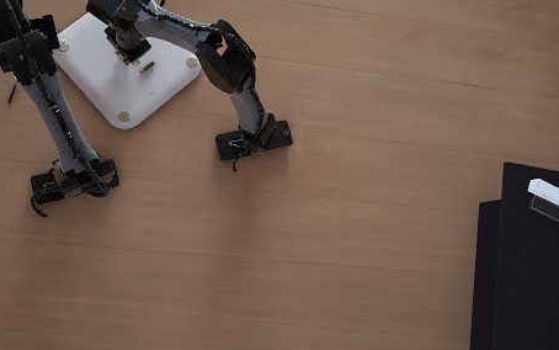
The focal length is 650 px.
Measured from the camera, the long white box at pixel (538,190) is 1.75 metres away.
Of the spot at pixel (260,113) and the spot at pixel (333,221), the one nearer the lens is the spot at pixel (260,113).
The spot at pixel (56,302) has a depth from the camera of 1.52 metres.
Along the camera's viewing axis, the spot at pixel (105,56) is 1.61 metres out.
